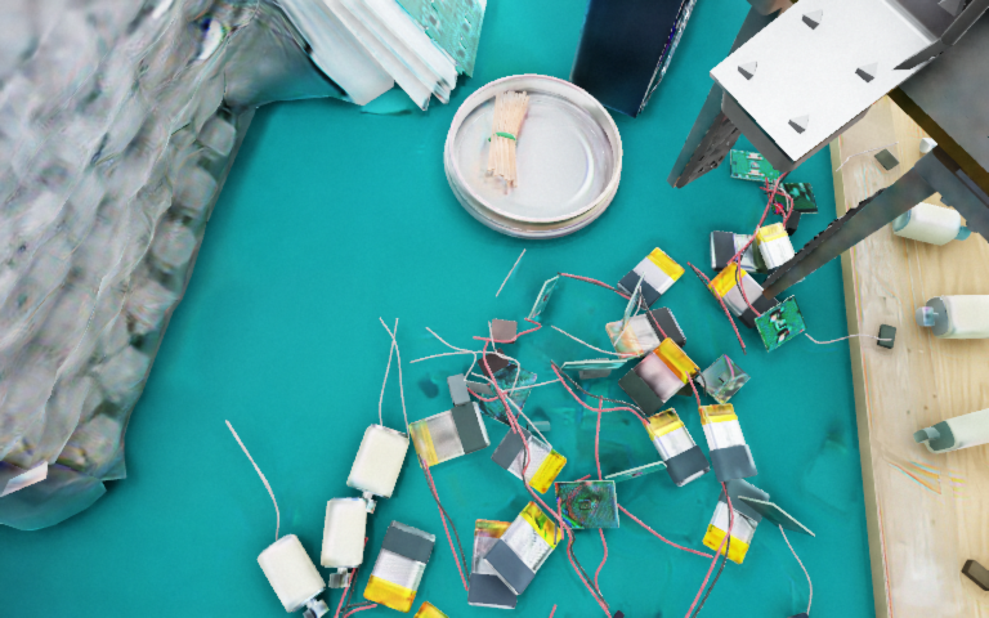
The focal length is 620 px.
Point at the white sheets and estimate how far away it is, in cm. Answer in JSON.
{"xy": [392, 34], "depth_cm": 30.3}
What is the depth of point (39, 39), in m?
0.193
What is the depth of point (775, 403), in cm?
29.1
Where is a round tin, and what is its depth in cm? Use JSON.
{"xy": [537, 124], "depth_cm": 33.4}
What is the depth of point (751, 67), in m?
0.132
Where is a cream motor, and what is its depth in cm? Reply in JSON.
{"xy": [370, 478], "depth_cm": 25.6}
